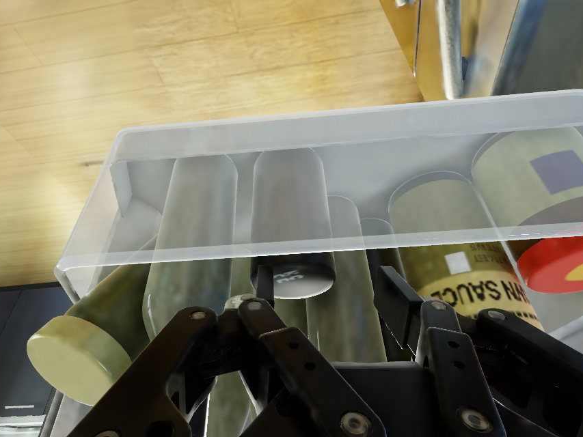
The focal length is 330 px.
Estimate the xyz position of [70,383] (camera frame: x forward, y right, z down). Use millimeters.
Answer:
(163, -110, 83)

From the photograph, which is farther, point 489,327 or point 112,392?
point 489,327

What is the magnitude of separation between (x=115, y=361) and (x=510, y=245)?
225mm

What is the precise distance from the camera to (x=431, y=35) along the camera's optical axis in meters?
0.41

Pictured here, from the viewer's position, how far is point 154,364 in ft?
0.28

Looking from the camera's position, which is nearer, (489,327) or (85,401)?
(489,327)

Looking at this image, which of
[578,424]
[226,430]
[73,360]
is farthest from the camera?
[226,430]

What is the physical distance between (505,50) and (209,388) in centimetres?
30.5

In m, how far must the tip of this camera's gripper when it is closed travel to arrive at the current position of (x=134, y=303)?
0.10

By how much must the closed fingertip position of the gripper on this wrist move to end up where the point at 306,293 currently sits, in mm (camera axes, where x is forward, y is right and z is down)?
(27, -7, 12)

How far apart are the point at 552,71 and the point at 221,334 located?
1.074ft

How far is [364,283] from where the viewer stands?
0.22 m

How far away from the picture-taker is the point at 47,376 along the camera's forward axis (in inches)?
6.53

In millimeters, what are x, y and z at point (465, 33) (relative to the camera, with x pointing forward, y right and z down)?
(319, 165, -177)

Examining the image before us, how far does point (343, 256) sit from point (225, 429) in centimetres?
15.1

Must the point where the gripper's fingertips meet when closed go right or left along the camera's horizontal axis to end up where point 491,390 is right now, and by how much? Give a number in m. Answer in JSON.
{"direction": "right", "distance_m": 0.053}

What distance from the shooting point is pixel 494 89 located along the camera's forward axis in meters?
0.28

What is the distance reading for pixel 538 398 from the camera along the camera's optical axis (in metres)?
0.10

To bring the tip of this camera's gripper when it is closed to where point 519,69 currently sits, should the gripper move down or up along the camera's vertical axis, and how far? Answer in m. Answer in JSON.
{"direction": "up", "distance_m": 0.152}

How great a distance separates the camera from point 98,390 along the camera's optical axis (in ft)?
0.52

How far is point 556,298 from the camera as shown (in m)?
0.25

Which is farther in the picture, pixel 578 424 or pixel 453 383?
pixel 578 424

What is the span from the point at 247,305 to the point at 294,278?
6.6 cm

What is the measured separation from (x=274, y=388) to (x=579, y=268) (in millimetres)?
181

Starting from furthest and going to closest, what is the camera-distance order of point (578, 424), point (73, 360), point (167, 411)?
point (73, 360) > point (578, 424) > point (167, 411)

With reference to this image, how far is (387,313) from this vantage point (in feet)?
0.49

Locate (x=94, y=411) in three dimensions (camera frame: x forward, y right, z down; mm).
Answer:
(69, -42, 41)
